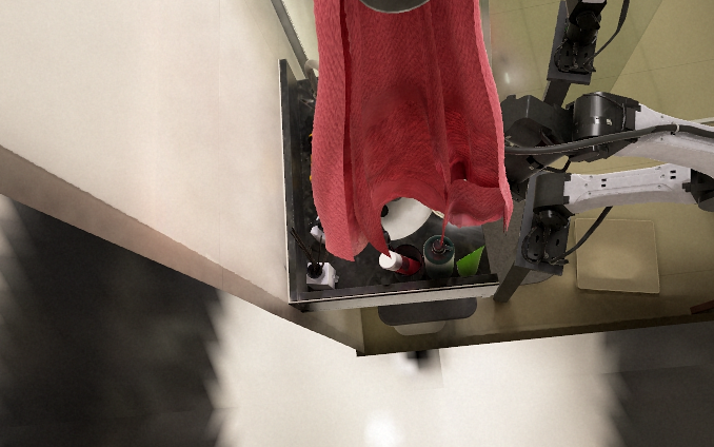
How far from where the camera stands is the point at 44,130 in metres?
0.39

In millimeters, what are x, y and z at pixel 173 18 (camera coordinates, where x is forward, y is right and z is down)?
(645, -244, -272)

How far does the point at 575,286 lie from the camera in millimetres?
1849

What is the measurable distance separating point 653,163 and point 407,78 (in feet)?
6.17

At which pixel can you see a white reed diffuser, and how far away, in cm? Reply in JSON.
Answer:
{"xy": [314, 279], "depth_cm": 100.3}

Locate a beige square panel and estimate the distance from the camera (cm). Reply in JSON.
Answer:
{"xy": [600, 258], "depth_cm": 184.3}

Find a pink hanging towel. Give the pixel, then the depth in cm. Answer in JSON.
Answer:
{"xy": [440, 117], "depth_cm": 45.1}

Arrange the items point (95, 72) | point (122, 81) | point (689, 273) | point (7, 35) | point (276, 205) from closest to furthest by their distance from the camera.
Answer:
point (7, 35), point (95, 72), point (122, 81), point (276, 205), point (689, 273)

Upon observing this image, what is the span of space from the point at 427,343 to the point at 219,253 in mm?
1346

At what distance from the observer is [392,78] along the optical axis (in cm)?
44.5

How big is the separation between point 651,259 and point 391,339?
3.317 feet

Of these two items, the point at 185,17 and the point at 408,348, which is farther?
the point at 408,348

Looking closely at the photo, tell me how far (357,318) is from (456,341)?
1.270ft

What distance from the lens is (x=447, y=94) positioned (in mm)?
457

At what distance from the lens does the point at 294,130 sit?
45.85 inches

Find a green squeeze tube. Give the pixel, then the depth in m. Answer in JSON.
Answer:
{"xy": [468, 266], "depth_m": 0.948}

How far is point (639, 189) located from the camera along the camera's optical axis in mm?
805

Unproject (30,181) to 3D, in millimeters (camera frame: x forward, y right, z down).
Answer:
(363, -245, -31)

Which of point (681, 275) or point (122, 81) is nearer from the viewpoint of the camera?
point (122, 81)

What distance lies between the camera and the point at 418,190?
0.72 meters

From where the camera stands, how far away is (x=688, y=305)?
5.789ft
